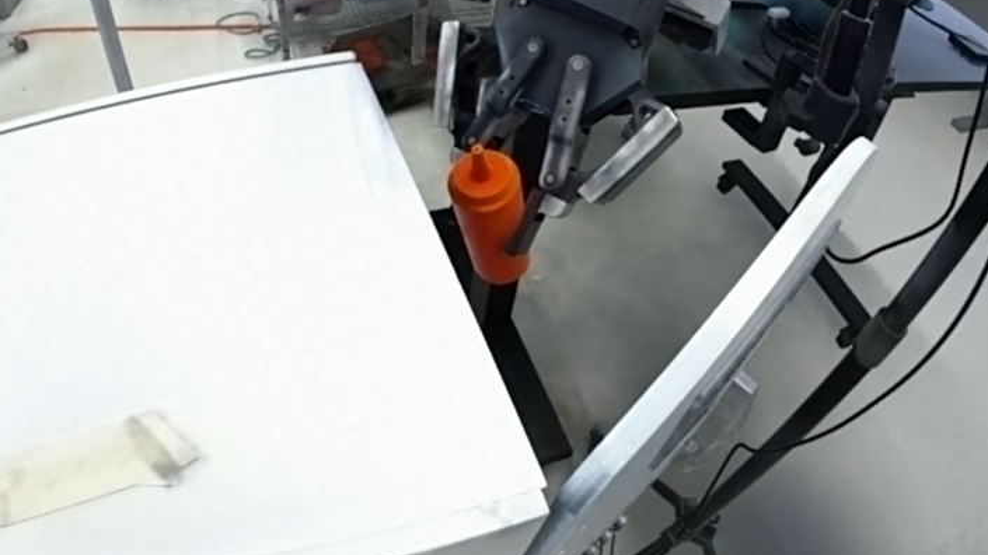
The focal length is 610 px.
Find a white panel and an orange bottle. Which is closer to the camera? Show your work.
White panel: pixel (709, 360), depth ≈ 14.6 cm
Orange bottle: pixel (492, 209), depth ≈ 27.9 cm
Compare the depths: 14.6 < 27.9
Closer: white panel
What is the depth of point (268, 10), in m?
1.780
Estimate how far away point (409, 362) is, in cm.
18.6
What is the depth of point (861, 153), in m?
0.190
